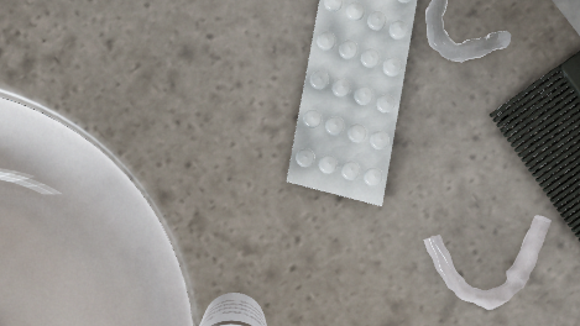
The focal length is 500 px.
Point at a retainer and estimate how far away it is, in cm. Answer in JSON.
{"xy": [501, 292], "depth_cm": 25.0}
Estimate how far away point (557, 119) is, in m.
0.26
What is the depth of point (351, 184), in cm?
25.6
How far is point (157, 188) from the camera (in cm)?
26.0
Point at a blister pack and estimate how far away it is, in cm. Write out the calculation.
Pixel: (362, 136)
Opposite edges: (310, 50), (405, 68)
Apparent size = √((405 − 310)² + (68 − 50)²) = 97 px
Actual size ≈ 5.0 cm
Distance = focal length × actual size ÷ apparent size = 500 × 5.0 ÷ 97 = 25.8 cm
